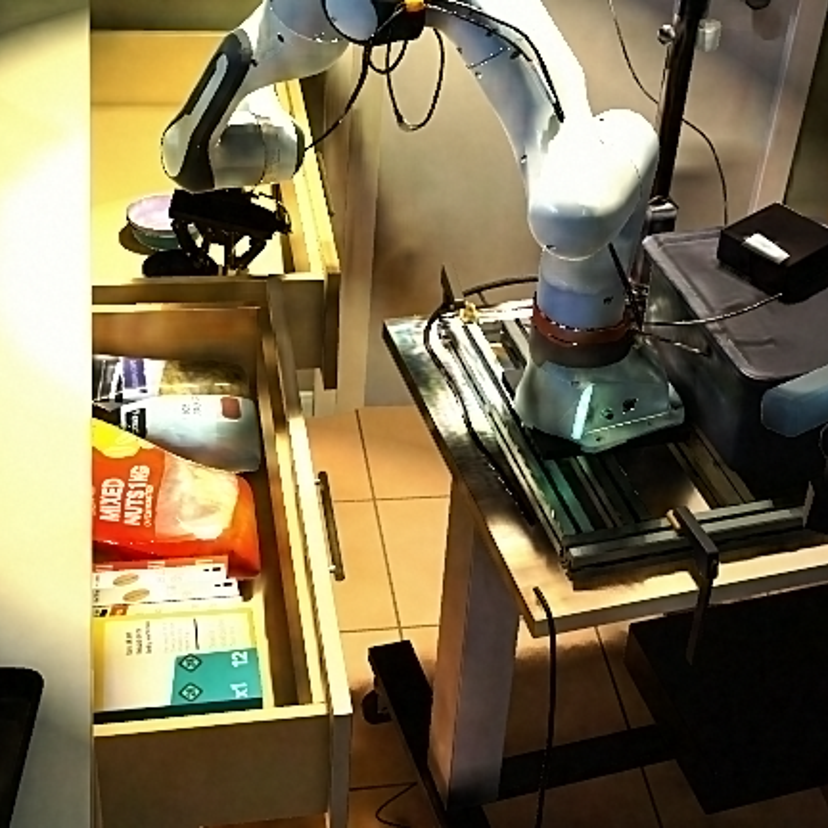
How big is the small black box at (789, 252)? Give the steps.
Physical size ≈ 13.7 cm
Opposite edges: (733, 224), (825, 271)
Size in the image = sqrt((825 - 733)^2 + (271 - 224)^2) = 103 px
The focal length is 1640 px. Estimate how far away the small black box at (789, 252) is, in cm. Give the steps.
Depth = focal length * physical size / size in the image = 1640 * 13.7 / 103 = 218.1 cm
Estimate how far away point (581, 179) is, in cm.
182.1
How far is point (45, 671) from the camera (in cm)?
151.3
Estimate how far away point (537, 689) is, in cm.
284.7
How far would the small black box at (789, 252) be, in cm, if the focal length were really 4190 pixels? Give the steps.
Depth = focal length * physical size / size in the image = 4190 * 13.7 / 103 = 557.3 cm
